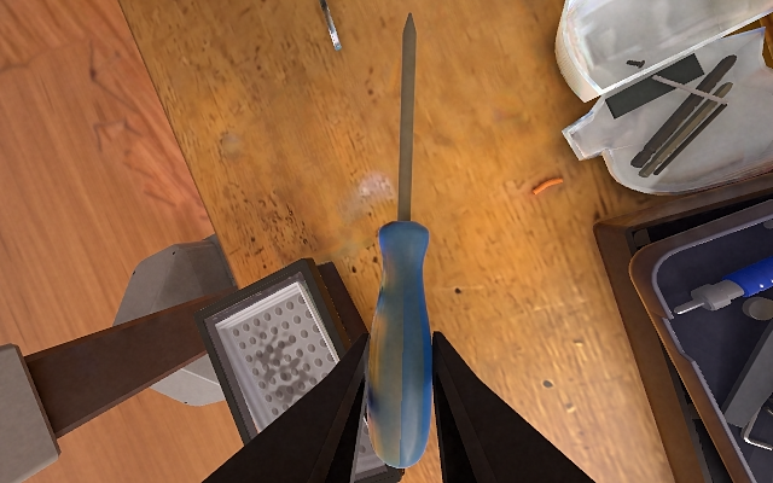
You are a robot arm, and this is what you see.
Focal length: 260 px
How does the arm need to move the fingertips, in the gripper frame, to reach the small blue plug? 146mm to the right, 24mm up, 23mm forward.
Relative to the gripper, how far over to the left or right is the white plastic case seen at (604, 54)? 111mm to the right.
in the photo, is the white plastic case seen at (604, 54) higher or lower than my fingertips Higher.
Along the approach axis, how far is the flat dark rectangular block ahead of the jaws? 89mm.
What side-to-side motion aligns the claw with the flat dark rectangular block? 128mm to the right.
